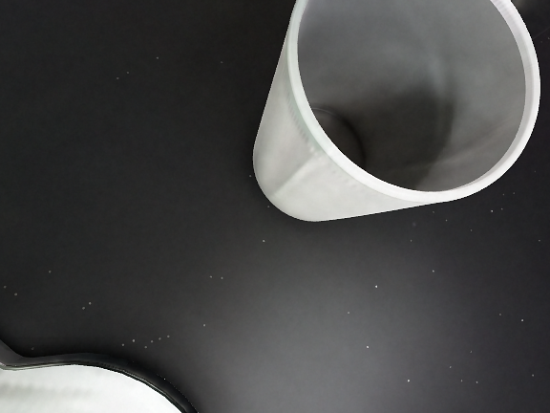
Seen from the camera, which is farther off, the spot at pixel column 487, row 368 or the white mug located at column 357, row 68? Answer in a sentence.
Between the white mug located at column 357, row 68 and the spot at pixel column 487, row 368, the one that lies farther from the camera is the spot at pixel column 487, row 368.
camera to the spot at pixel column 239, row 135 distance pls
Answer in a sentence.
The camera is separated from the spot at pixel column 239, row 135 by 24.1 centimetres.
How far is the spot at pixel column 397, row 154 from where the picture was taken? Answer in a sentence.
Judging by eye, the spot at pixel column 397, row 154 is 21.2 centimetres from the camera.
